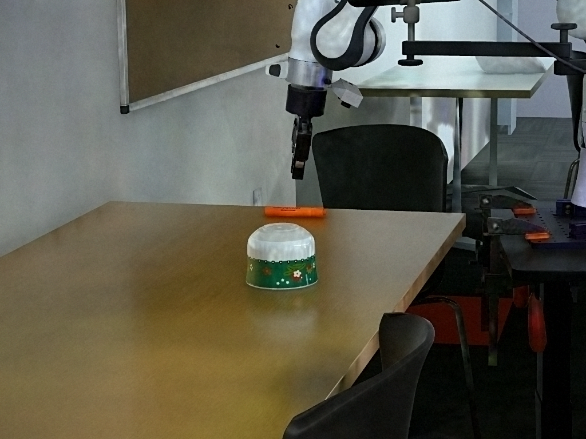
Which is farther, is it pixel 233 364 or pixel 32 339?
pixel 32 339

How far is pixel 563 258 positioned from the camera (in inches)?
93.88

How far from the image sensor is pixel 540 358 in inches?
102.62

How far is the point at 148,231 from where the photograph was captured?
2.869 meters

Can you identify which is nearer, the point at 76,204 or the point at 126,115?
the point at 76,204

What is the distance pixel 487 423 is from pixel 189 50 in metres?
1.263

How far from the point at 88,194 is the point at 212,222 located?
0.965ft

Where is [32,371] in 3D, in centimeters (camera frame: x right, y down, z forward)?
(-34.9, 20.5, 201.4)

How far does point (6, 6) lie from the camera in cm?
267.4

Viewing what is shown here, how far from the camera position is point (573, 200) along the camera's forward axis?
2.558 m

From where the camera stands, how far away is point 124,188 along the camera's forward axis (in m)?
3.261

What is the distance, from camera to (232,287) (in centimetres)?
243.7

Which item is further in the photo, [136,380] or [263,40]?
[263,40]

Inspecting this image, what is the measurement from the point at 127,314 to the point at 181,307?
0.088 m

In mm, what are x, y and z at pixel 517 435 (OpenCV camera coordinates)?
(576, 557, 3861)

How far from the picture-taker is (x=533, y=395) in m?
4.189

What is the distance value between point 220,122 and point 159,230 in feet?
3.479

